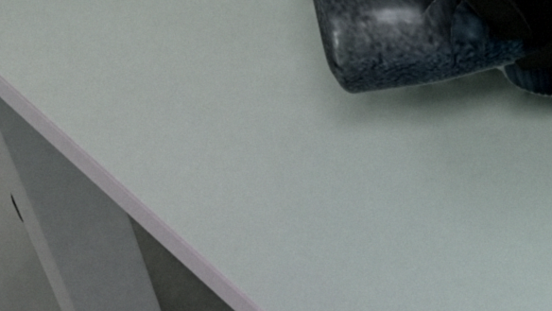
which one is more distant pixel [542, 85] or pixel [166, 272]
=> pixel [166, 272]
Estimate depth: pixel [538, 91].
=> approx. 0.462 m
Tell me how far into the scene pixel [439, 6] sits, measured from the camera.
=> approx. 0.433 m
What distance is pixel [408, 71] from the camera at?
=> approx. 0.448 m
Report the depth value at pixel [503, 48].
=> approx. 0.441 m
How far from the camera would you say pixel [420, 29] is?
=> approx. 0.441 m
